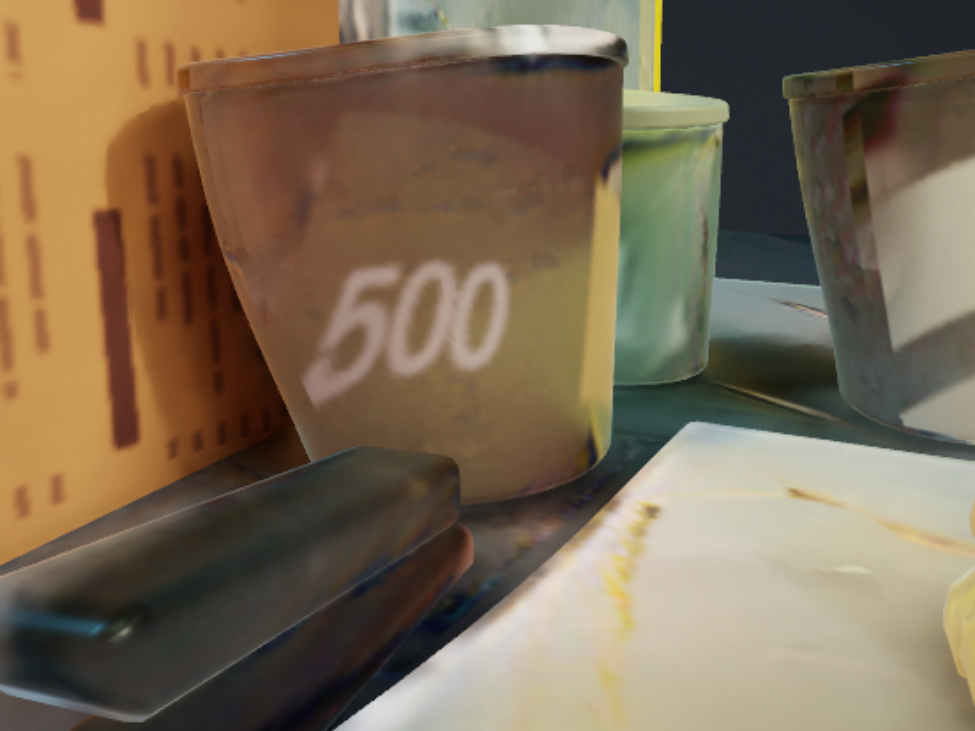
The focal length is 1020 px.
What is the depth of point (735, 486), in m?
0.267
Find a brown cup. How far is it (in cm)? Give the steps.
Pixel: (468, 237)
Edge pixels: (243, 309), (618, 262)
Apparent span = sqrt((618 - 243)^2 + (309 - 262)^2) = 378 px
Actual span: about 10.7 cm
Depth = focal length * actual span / apparent span = 1020 * 10.7 / 378 = 28.9 cm
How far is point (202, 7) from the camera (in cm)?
30.5
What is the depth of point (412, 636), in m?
0.218
